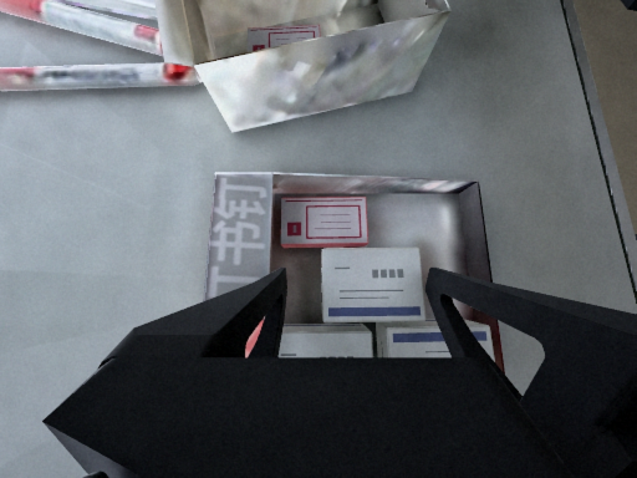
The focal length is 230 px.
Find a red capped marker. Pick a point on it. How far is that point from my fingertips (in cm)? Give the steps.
Where the fingertips would meet: at (357, 278), depth ~ 12.2 cm
Red capped marker: at (25, 9), depth ~ 17.7 cm
Forward = object depth - fingertip depth = 17.7 - 12.2 = 5.5 cm
Right of the fingertips ~ -24.1 cm
Down from the fingertips ~ -19.4 cm
Distance = sqrt(forward**2 + right**2 + down**2) = sqrt(5.5**2 + (-24.1)**2 + (-19.4)**2) = 31.4 cm
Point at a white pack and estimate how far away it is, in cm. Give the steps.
Location: (396, 290)
Edge pixels: (322, 285), (422, 285)
Size in the image = 422 - 322 = 100 px
Physical size ~ 5.3 cm
Depth = focal length * physical size / size in the image = 230 * 5.3 / 100 = 12.2 cm
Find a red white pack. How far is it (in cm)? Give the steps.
Location: (312, 215)
Edge pixels: (281, 222), (367, 222)
Size in the image = 367 - 281 = 86 px
Physical size ~ 5.3 cm
Depth = focal length * physical size / size in the image = 230 * 5.3 / 86 = 14.2 cm
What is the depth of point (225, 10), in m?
0.17
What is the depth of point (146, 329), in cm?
4.7
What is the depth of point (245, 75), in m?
0.13
